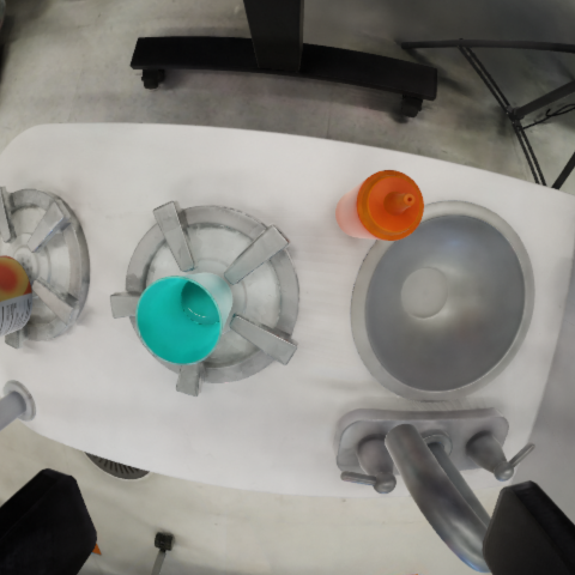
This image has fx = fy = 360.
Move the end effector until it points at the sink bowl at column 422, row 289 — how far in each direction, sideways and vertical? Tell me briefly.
Just 4.4 inches right and 0.3 inches up.

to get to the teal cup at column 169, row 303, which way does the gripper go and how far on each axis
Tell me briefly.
3.3 inches left, 0.6 inches up and 5.9 inches forward, gripper frame.

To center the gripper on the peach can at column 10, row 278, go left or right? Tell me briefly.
Left, I think.

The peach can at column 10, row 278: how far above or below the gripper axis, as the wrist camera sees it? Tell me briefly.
Just 1.1 inches up.

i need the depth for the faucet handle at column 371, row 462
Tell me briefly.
8.7 inches or so.

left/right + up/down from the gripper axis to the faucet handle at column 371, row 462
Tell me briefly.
The gripper should go 2.0 inches right and 4.1 inches down.

